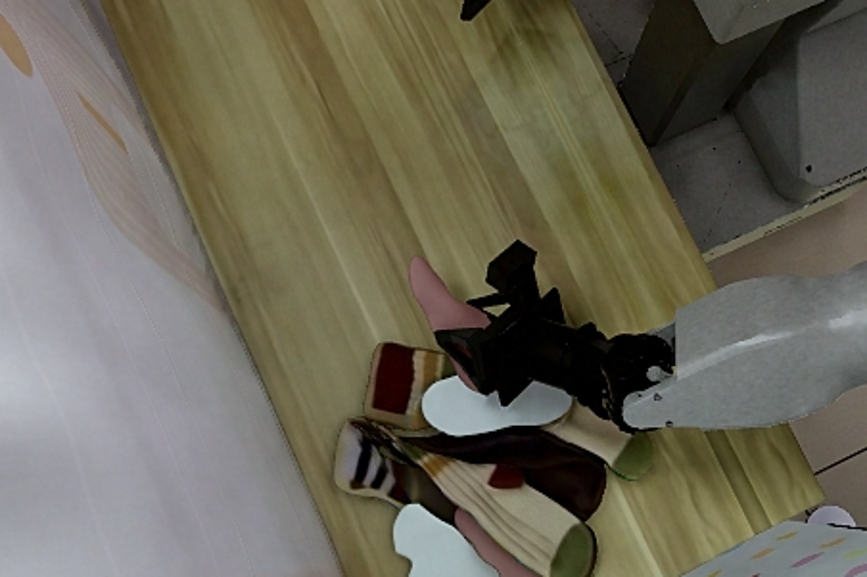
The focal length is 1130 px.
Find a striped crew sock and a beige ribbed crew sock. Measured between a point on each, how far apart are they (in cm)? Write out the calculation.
Striped crew sock: at (411, 376), depth: about 120.7 cm
Beige ribbed crew sock: at (493, 493), depth: about 116.1 cm
Offset in the image plane: about 14.4 cm
Depth offset = 120.7 - 116.1 = 4.6 cm
Distance = sqrt(offset in the image plane^2 + depth offset^2) = sqrt(14.4^2 + 4.6^2) = 15.1 cm
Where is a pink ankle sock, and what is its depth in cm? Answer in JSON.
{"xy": [422, 278], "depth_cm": 109.2}
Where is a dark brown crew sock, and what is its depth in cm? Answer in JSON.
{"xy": [516, 447], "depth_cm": 118.9}
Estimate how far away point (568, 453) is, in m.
1.19
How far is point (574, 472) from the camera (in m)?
1.19
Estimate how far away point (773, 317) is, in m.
0.89
